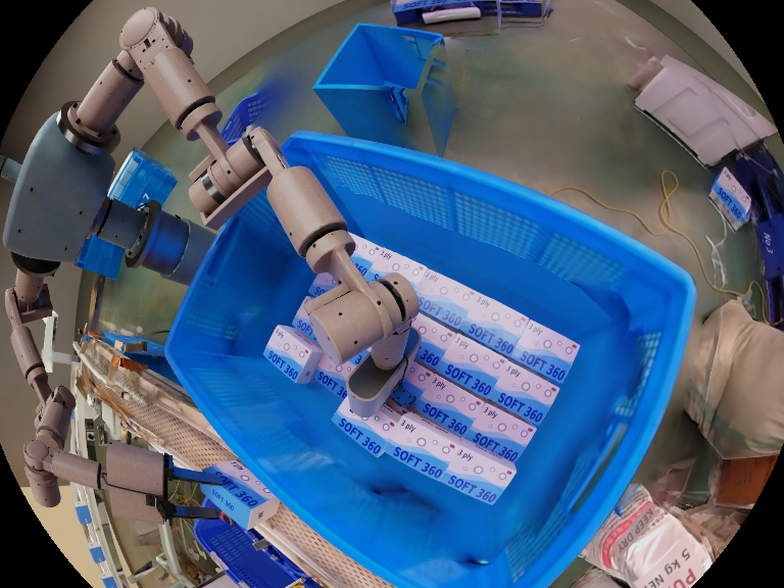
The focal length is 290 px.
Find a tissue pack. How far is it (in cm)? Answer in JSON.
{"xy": [484, 323], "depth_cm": 56.6}
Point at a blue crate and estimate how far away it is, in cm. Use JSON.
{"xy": [394, 97], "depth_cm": 96.8}
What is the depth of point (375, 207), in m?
0.646
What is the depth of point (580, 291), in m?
0.437
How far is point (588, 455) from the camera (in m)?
0.308
